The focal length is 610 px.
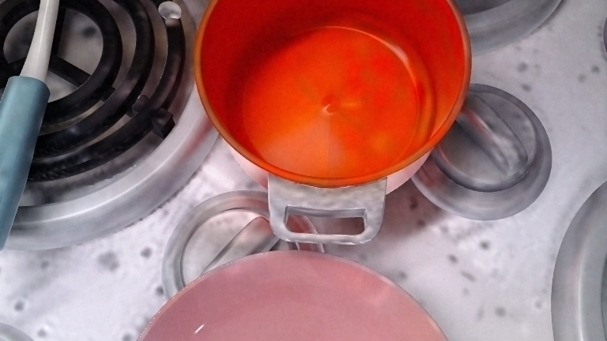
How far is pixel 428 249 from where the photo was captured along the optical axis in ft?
0.694

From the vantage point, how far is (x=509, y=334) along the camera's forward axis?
0.201 metres

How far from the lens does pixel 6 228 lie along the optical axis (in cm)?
18.2

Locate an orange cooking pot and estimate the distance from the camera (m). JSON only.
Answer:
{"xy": [329, 69], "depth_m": 0.229}

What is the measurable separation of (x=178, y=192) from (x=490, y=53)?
13.3cm

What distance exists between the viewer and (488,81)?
9.39 inches

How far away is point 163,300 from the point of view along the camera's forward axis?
20.2 cm

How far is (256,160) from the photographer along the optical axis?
0.177 metres

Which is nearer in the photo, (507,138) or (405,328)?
(405,328)

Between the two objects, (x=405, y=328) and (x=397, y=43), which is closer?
(x=405, y=328)

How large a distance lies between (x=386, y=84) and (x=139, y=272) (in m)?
0.110

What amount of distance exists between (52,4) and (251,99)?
0.075 m

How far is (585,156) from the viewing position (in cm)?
22.7

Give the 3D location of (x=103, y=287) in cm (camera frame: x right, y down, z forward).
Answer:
(-6.6, 3.9, 20.3)

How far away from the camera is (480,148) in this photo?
0.702ft

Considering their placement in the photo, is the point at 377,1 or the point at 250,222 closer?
the point at 250,222

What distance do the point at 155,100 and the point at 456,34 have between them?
0.102m

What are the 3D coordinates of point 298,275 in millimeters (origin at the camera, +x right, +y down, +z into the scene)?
(-2, 31, 181)
